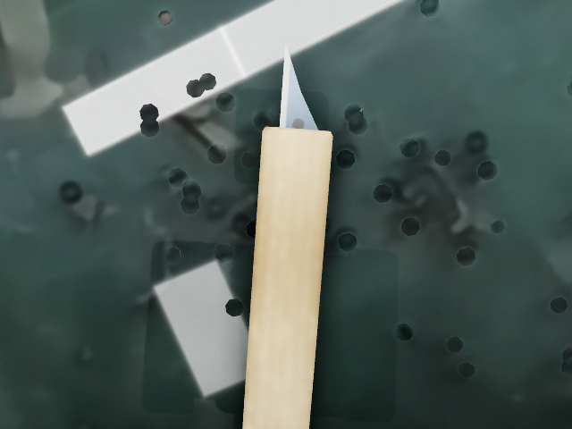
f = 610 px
Check whether the distance from the camera to the wooden handled trimming knife at (290,371) exceeds 9 inches. Reply YES or NO. -> NO
Find the distance between the surface at (184,180) and the camera. -> 5.4 inches
How far from the surface at (308,213) is the wooden handled trimming knife at (290,371)? -> 1.4 inches
Kindly provide the distance between the surface at (184,180) and the surface at (265,315). -> 1.4 inches
What distance is the surface at (265,427) from the camera at? -> 5.4 inches
Give the depth of the surface at (291,124) relative to the camera. -> 5.2 inches
